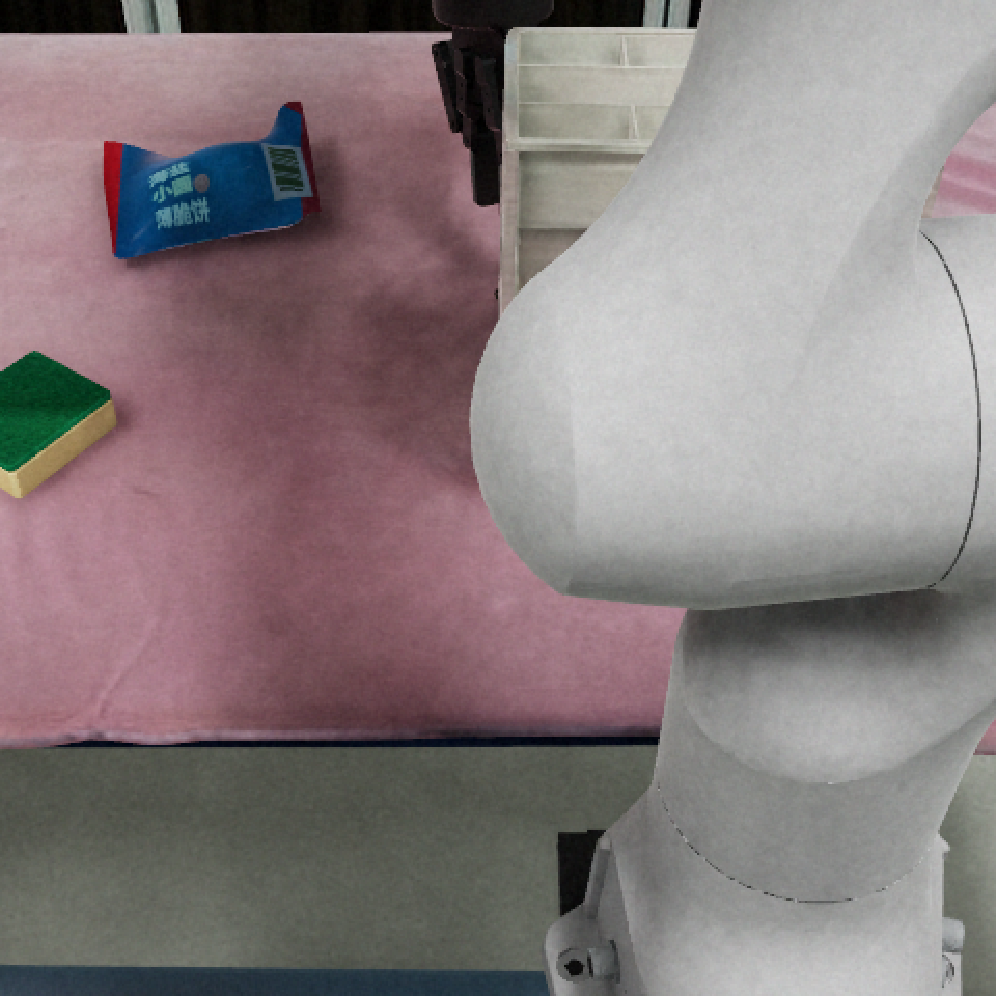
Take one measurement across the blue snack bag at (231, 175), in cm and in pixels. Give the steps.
Real size ≈ 14.7 cm
Opposite edges: (106, 199), (313, 160)
Size in pixels = sqrt((313 - 106)^2 + (199 - 160)^2) = 211 px
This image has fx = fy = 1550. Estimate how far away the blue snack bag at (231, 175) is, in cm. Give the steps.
Distance = focal length * real size / size in pixels = 1550 * 14.7 / 211 = 108.0 cm
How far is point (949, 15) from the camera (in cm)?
37.1
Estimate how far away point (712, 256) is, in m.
0.398
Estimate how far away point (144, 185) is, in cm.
106.5
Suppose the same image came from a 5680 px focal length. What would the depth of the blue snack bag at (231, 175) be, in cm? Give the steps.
Distance = focal length * real size / size in pixels = 5680 * 14.7 / 211 = 395.7 cm
